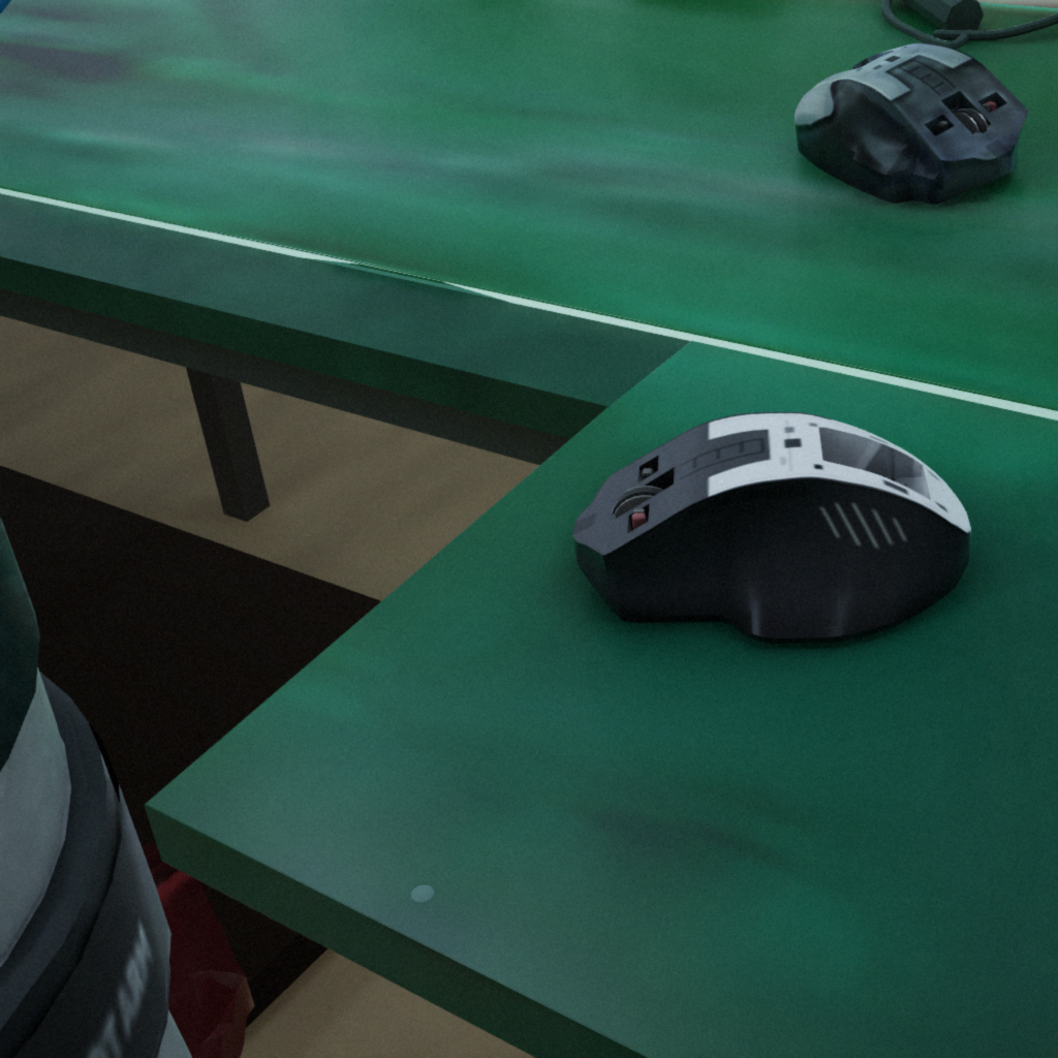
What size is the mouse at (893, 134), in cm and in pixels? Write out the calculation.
Physical span: about 8.7 cm
Edge pixels: (818, 167), (1004, 86)
Span in the image = sqrt((1004 - 818)^2 + (167 - 86)^2) = 203 px
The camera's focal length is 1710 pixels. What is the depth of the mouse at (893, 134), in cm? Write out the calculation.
Depth = focal length * physical span / span in the image = 1710 * 8.7 / 203 = 73.3 cm
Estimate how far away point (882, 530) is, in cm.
48.6
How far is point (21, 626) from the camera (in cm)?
19.7
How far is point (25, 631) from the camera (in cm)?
19.9
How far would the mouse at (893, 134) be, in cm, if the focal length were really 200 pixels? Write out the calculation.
Depth = focal length * physical span / span in the image = 200 * 8.7 / 203 = 8.6 cm
